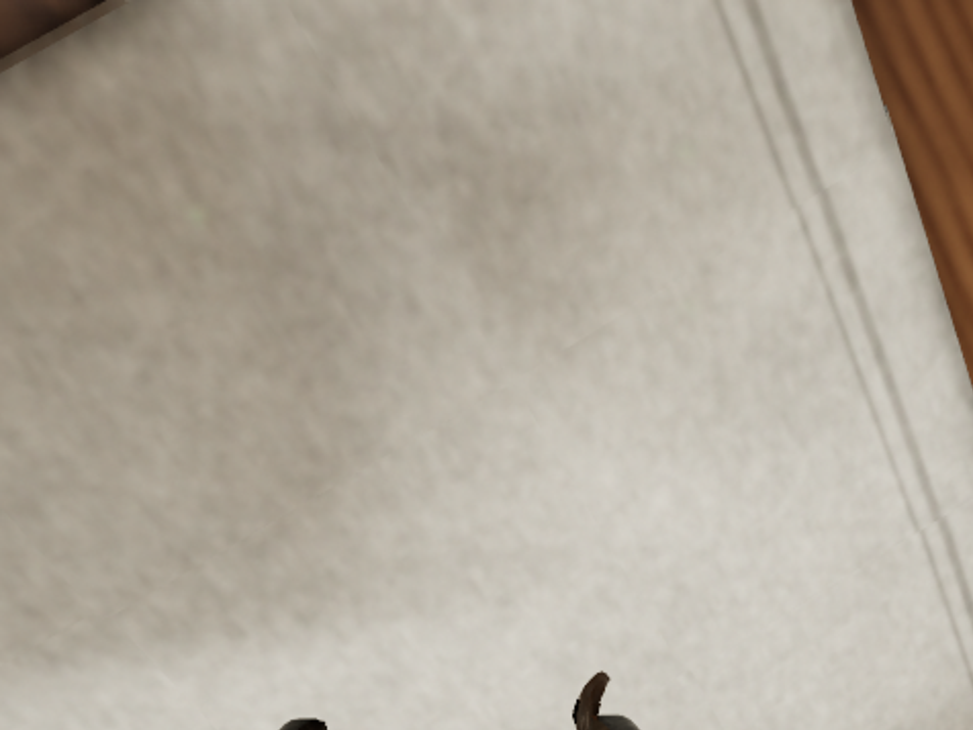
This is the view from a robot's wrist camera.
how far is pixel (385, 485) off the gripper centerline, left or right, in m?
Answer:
Left 0.011 m
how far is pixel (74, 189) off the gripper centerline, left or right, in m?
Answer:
Left 0.047 m
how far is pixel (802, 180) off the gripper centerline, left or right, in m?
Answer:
Right 0.051 m
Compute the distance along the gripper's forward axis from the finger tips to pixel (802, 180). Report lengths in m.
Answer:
0.075 m
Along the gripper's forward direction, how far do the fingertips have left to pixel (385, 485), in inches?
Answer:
2.4 in
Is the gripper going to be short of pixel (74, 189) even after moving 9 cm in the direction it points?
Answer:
No
